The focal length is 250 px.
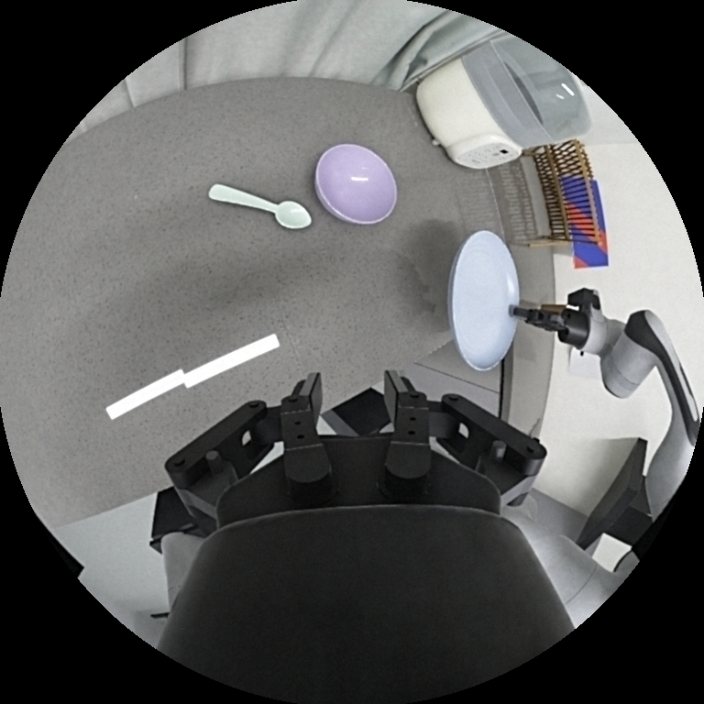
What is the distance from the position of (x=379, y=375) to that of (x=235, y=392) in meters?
0.26

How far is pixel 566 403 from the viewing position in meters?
1.07

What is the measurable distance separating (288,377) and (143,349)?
22.7cm

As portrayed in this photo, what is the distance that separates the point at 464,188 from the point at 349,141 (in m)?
0.33

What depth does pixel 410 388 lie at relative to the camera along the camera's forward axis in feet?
0.44

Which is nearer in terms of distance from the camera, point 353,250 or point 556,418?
point 353,250

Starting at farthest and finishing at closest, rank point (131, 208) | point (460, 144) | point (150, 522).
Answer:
1. point (150, 522)
2. point (460, 144)
3. point (131, 208)

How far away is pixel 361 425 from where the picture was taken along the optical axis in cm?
58.0

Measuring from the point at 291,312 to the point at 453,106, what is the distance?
52.9 cm

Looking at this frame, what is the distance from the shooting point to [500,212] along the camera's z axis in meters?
0.57

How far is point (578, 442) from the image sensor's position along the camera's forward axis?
3.345 ft

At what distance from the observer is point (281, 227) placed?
317 mm

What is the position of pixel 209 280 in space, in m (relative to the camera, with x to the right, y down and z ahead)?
(-0.194, -0.097, 0.285)

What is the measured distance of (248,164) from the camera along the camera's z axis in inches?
10.45

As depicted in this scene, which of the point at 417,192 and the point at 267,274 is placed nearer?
the point at 267,274

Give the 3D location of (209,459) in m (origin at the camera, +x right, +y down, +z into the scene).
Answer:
(-0.049, 0.037, 0.068)

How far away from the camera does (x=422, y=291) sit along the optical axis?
0.47 meters
